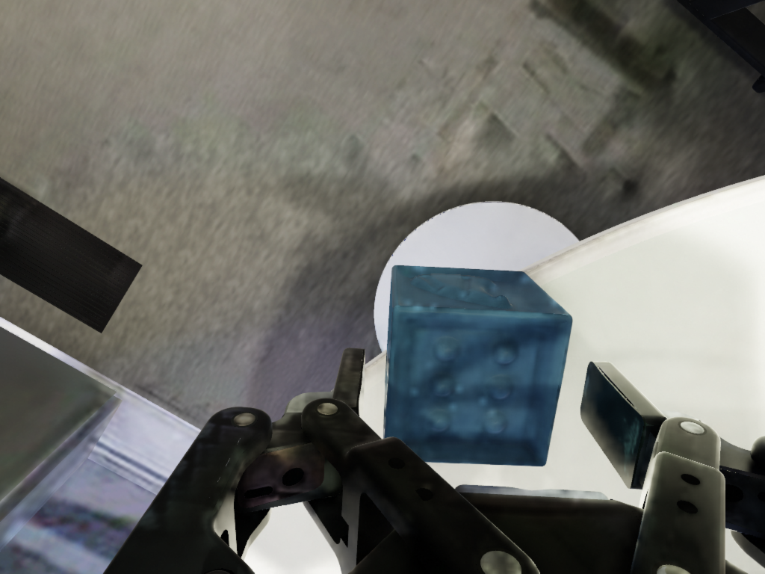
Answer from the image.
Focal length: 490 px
What's the along-axis gap between the gripper tips and the spot at pixel (609,471)?
3.8 cm
Along the approach direction, how far must the gripper still advance to reach the spot at pixel (725,261)?
3.8 cm
What do the fingertips have to move, sideways, up/down and forward/back, to reach the spot at pixel (575,442)?
right by 5.6 cm; down by 5.4 cm; forward by 3.8 cm
How do I reposition the tool tip sideways and up or down so it's aimed at the spot at pixel (609,471)?
right by 7.3 cm; down by 6.9 cm
